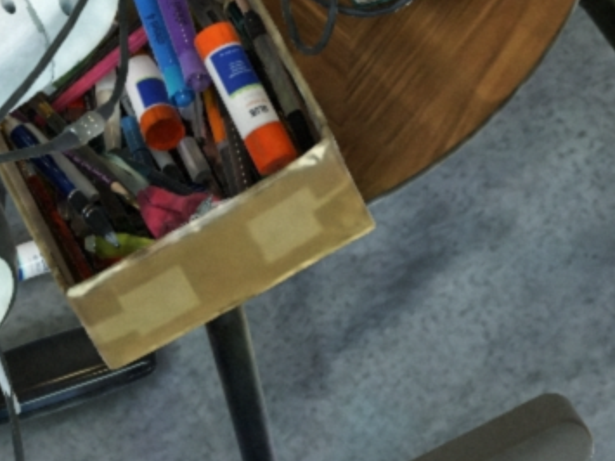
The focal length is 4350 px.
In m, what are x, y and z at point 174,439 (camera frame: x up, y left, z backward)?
(-0.162, 0.103, -3.372)

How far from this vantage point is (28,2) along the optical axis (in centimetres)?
250.8

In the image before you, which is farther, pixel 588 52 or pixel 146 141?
pixel 588 52

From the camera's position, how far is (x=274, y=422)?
3.350 meters

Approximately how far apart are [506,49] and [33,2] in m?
0.476

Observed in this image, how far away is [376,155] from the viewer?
287.2 cm

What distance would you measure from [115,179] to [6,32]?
0.363 meters

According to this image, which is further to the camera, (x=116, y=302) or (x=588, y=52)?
(x=588, y=52)

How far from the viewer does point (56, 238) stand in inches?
114.44

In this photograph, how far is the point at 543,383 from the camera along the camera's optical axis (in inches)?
130.64

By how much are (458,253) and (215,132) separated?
57.4 centimetres

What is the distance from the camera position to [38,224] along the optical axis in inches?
111.41

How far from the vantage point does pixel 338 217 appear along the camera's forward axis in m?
2.818

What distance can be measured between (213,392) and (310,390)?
82mm

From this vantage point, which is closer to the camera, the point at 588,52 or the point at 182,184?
the point at 182,184

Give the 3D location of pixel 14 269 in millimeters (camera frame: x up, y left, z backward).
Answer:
(-23, 169, -2518)

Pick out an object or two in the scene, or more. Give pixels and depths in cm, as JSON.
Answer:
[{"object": "glue stick", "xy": [239, 96], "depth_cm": 281.4}]

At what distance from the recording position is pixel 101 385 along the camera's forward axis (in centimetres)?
338.0
